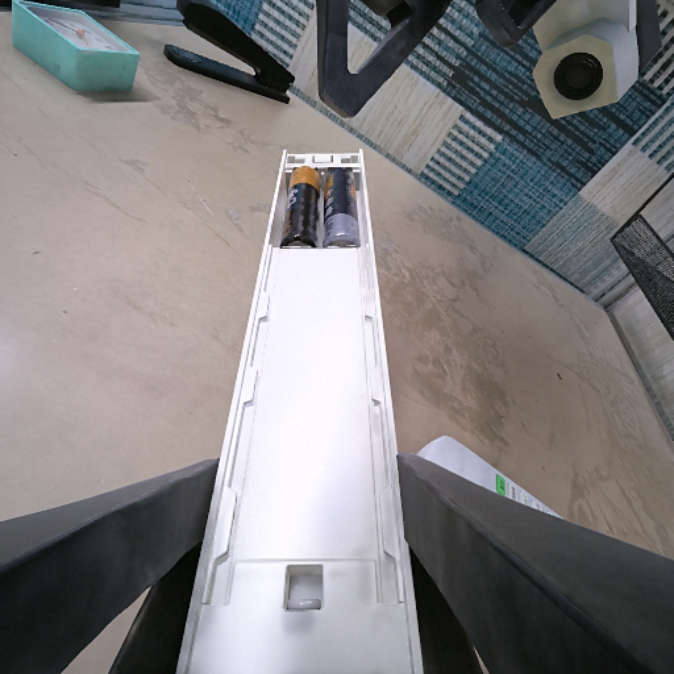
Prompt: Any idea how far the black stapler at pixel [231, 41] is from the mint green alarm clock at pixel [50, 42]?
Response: 0.213 m.

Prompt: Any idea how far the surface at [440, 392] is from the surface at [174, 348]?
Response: 0.168 m.

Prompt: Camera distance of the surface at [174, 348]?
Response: 0.199 m.

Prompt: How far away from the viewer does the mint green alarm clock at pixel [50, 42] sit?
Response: 0.294 m.

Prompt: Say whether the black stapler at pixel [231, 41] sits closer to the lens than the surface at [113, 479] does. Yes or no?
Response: No.

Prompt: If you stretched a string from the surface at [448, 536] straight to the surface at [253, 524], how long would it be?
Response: 0.033 m.

